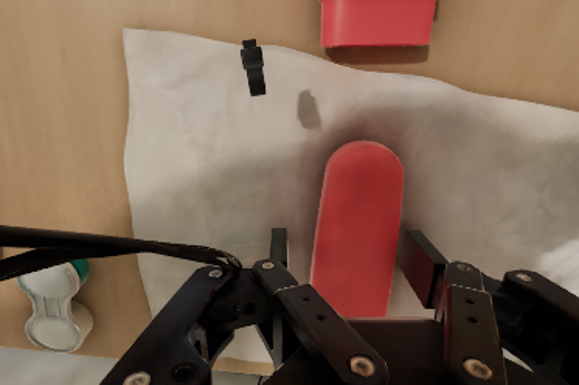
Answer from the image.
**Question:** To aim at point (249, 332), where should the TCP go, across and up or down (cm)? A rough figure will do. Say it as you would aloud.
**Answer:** Left by five centimetres, down by six centimetres

